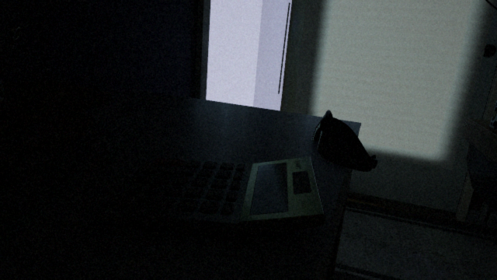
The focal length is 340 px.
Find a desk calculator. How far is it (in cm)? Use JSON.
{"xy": [238, 204], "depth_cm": 21.9}
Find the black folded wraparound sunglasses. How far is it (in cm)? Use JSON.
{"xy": [334, 136], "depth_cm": 35.5}
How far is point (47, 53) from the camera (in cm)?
52.7
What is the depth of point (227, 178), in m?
0.26
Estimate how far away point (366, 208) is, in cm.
189.6
